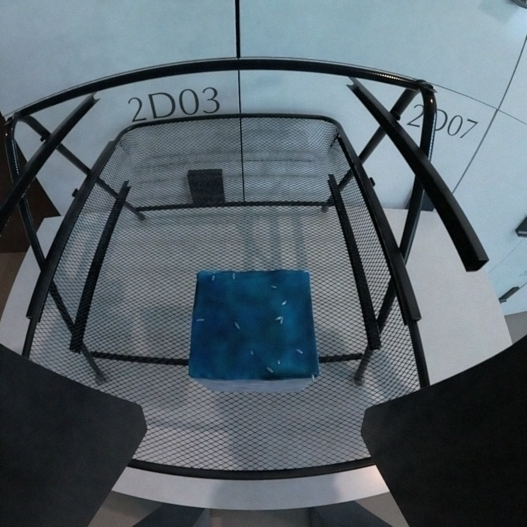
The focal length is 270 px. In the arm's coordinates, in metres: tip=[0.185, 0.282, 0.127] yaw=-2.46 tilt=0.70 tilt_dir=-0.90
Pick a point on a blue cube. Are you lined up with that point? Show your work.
Blue cube: at (234, 318)
Spot straight below the gripper: (256, 422)
Offset right in the picture ≈ -0.009 m
Offset up in the picture ≈ 0.049 m
Picture right, in the arm's axes = (cos(yaw), sin(yaw)) = (cos(-2.46), sin(-2.46)) = (-0.777, -0.630)
Picture up, in the arm's axes = (-sin(yaw), cos(yaw)) = (0.630, -0.777)
Move = offset right × picture right + offset up × picture up = -0.009 × (-0.777, -0.630) + 0.049 × (0.630, -0.777) = (0.038, -0.032) m
Target = tip + move = (0.185, 0.282) + (0.038, -0.032) = (0.223, 0.250) m
Distance to move = √(0.038² + (-0.032)²) = 0.050 m
Lined up (within 0.02 m)? 0.050 ≥ 0.02, so no
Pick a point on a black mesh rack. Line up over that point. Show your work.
Black mesh rack: at (433, 184)
Spot straight below the gripper: (256, 422)
Offset right in the picture ≈ 0.101 m
Offset up in the picture ≈ 0.111 m
Picture right, in the arm's axes = (cos(yaw), sin(yaw)) = (cos(-2.46), sin(-2.46)) = (-0.777, -0.630)
Picture up, in the arm's axes = (-sin(yaw), cos(yaw)) = (0.630, -0.777)
Move = offset right × picture right + offset up × picture up = 0.101 × (-0.777, -0.630) + 0.111 × (0.630, -0.777) = (-0.009, -0.150) m
Target = tip + move = (0.185, 0.282) + (-0.009, -0.150) = (0.176, 0.132) m
Distance to move = √((-0.009)² + (-0.150)²) = 0.150 m
Lined up before moving (within 0.02 m)? 0.150 ≥ 0.02, so no
